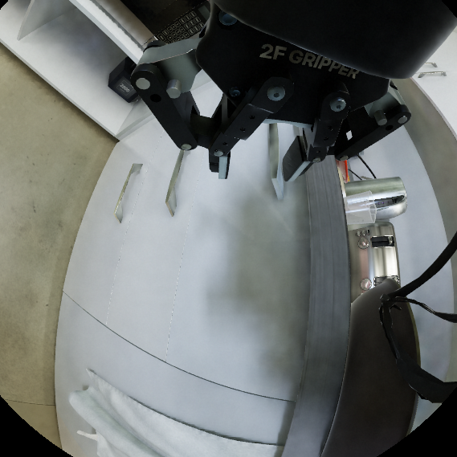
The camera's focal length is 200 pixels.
Is 300 mm more than the distance from the fingertips to the surface at (143, 417)?
No.
From the hand camera, give the surface at (266, 324)'s vertical offset from the gripper centerline. (in mm) Just the number. Positive means down.
146
tool tip to the surface at (275, 250), distance please
(in mm) Just the number.
113
How far ahead of your fingertips is the surface at (266, 324), counting only the way the gripper faces? (in mm) Just the number.
75
Tell me the sideways offset of the surface at (266, 324) relative to the end effector. (in mm) Just the number. Use signs: + is left.
-24
